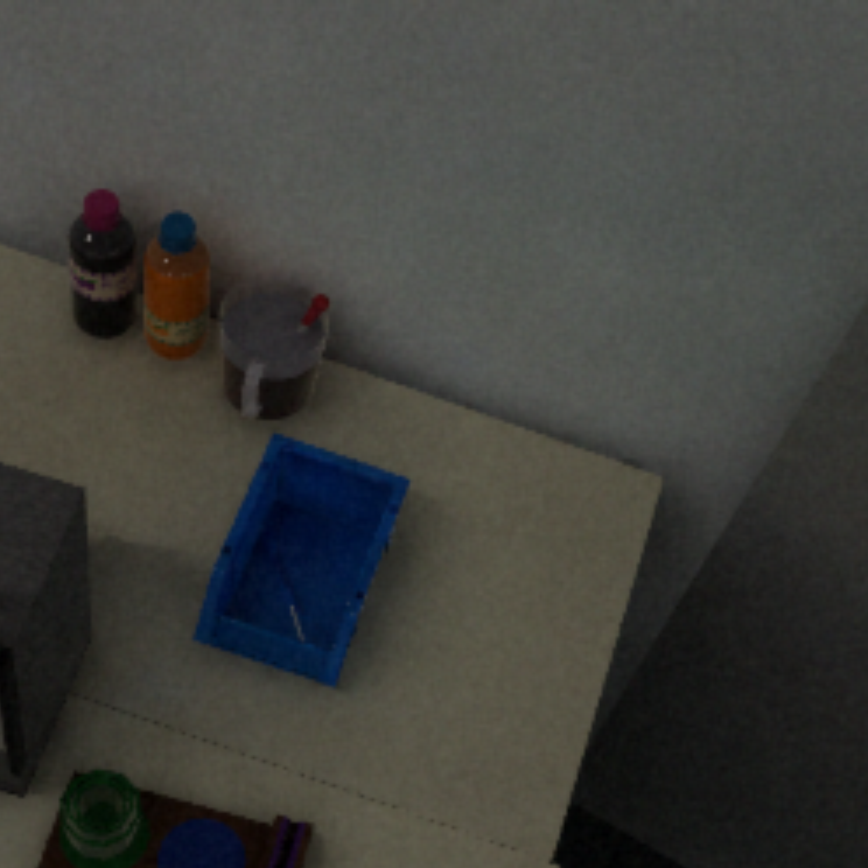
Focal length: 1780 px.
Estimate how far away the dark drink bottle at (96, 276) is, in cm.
151.0
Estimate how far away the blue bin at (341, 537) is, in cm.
148.2
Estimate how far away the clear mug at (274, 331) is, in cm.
156.1
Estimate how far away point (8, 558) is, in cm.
121.2
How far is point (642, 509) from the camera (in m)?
1.597
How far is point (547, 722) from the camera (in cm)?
147.1
